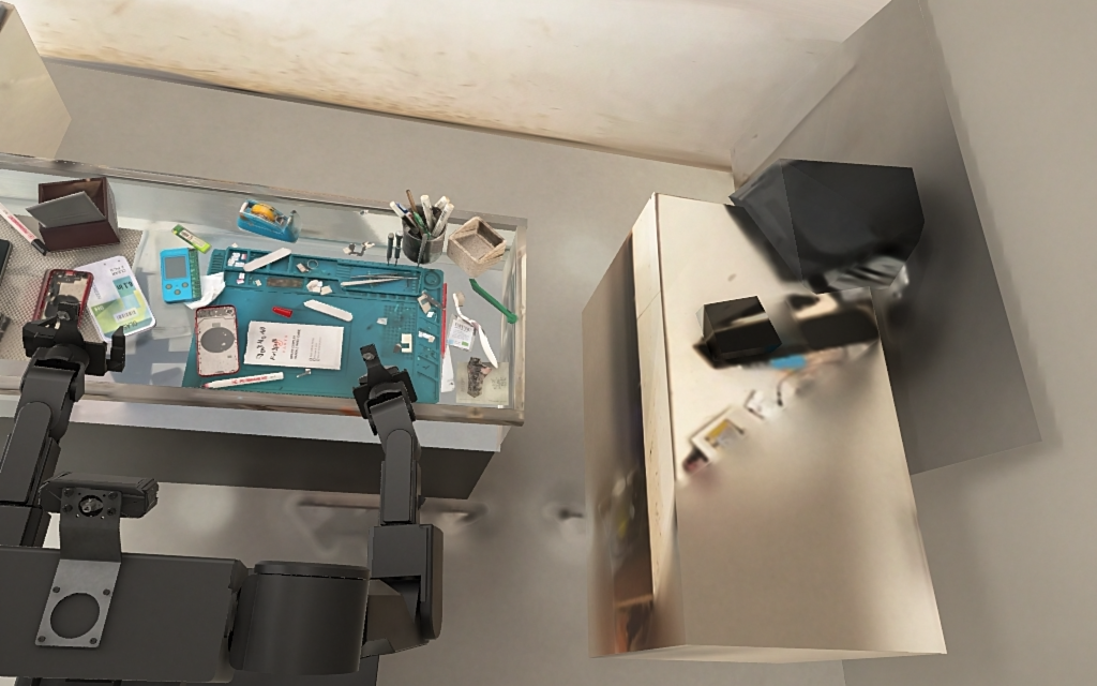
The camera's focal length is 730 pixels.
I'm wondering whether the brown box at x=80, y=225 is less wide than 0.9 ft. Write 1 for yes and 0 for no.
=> 1
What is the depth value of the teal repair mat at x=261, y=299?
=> Around 4.8 ft
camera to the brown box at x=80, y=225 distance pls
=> Around 4.4 ft
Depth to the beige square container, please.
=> Around 5.3 ft
